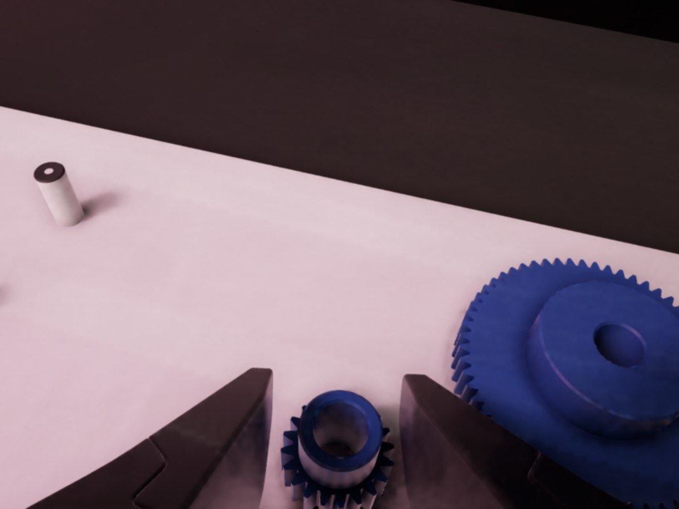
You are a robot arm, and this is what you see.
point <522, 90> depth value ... 222 mm
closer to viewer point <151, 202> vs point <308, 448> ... point <308, 448>
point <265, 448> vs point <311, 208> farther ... point <311, 208>
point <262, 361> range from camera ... 136 mm
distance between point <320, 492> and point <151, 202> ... 99 mm
